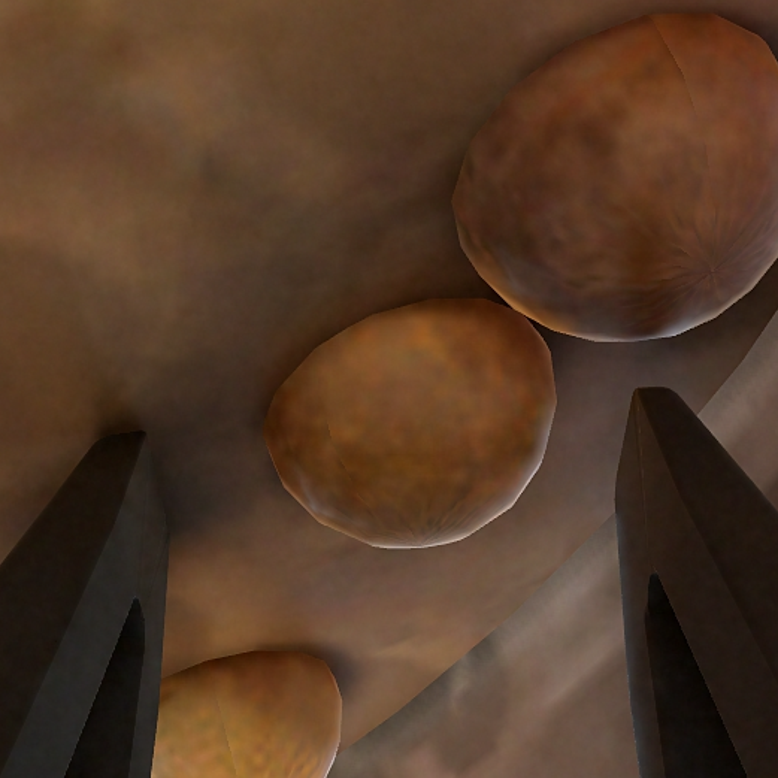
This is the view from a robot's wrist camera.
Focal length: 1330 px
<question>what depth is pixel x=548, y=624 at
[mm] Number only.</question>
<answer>152</answer>
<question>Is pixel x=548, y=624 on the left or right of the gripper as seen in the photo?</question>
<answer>right</answer>
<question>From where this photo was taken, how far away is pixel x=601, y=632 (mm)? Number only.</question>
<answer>146</answer>
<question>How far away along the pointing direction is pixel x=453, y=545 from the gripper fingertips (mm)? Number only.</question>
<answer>8</answer>
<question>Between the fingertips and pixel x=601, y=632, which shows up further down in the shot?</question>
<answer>pixel x=601, y=632</answer>
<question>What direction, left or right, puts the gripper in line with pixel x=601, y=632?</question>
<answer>right</answer>
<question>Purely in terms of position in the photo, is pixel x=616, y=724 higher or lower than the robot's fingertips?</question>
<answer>lower</answer>
